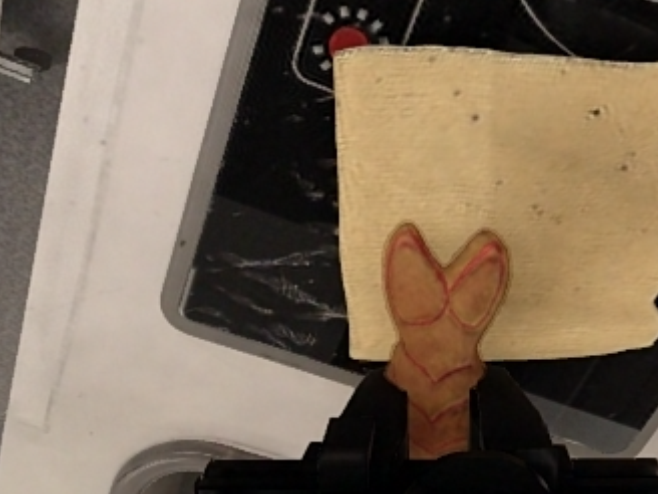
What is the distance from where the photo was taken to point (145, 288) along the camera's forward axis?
0.745ft

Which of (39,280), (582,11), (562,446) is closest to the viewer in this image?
(562,446)

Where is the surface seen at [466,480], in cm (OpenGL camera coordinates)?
(2.7, -4.4, -11.3)

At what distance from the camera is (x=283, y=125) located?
0.185 metres

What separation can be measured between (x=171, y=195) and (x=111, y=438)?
0.115m

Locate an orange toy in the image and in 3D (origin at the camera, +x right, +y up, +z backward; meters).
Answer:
(422, 320), at (0.024, -0.018, -0.148)

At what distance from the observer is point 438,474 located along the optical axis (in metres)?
0.114

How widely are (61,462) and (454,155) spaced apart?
21.2cm

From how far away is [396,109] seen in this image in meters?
0.170

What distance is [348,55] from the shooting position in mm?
166

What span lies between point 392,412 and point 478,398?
0.071 feet

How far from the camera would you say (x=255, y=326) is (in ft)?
0.731

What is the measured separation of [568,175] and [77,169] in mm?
159

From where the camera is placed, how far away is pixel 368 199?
0.186 meters

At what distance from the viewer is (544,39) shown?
15.9 centimetres

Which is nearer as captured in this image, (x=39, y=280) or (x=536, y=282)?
(x=536, y=282)

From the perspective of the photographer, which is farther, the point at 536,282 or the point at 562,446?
the point at 536,282

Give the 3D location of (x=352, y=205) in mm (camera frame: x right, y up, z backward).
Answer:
(8, 14, -188)
